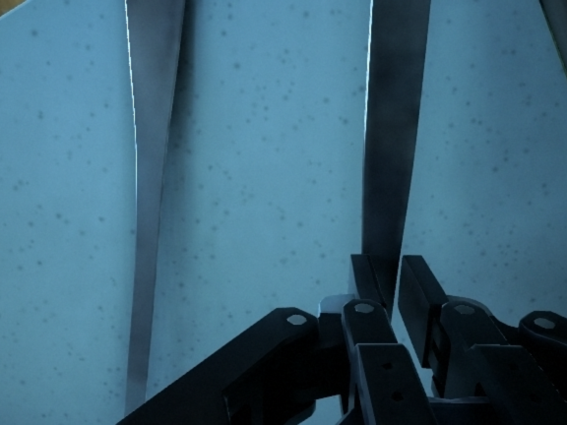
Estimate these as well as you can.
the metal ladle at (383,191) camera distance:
159 millimeters
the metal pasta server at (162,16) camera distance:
190 millimeters
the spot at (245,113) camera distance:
203 millimeters
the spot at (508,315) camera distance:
225 millimeters
